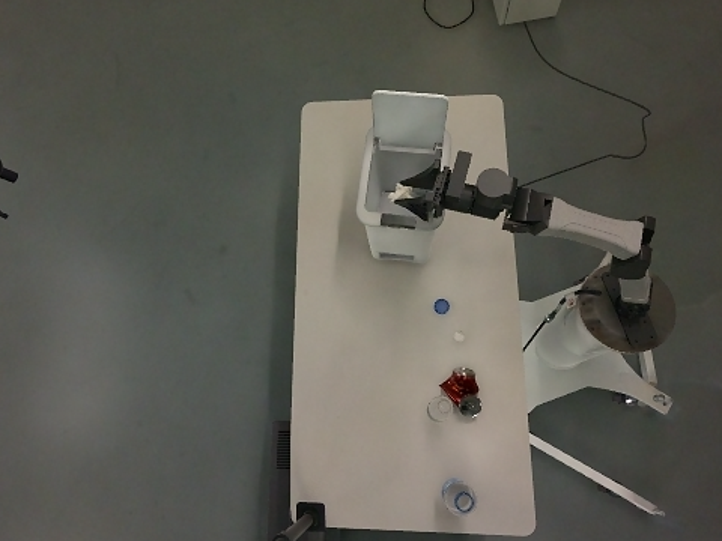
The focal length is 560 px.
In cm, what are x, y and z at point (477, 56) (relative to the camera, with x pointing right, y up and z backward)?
(53.1, 98.1, -258.6)

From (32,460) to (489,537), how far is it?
180.9cm

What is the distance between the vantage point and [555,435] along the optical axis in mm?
2113

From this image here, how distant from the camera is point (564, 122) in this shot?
246.2 centimetres

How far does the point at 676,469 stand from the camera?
205.3cm

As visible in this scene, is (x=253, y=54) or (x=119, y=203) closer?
(x=119, y=203)

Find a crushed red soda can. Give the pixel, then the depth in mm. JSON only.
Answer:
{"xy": [458, 386], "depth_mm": 1429}

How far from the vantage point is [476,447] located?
141.2 centimetres

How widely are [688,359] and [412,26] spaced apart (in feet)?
6.09

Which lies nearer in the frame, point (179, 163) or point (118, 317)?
point (118, 317)

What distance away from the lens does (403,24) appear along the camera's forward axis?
2.66 metres

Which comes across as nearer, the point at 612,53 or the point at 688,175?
the point at 688,175

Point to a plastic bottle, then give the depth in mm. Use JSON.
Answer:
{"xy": [462, 505], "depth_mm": 1374}

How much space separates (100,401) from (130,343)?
0.26 m

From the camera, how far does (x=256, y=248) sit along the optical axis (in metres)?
2.40

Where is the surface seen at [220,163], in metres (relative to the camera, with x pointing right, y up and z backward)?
(-0.642, 0.490, -2.532)

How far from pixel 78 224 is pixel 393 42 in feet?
5.49

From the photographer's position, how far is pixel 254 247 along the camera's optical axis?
7.896ft

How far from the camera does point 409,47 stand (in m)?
2.63
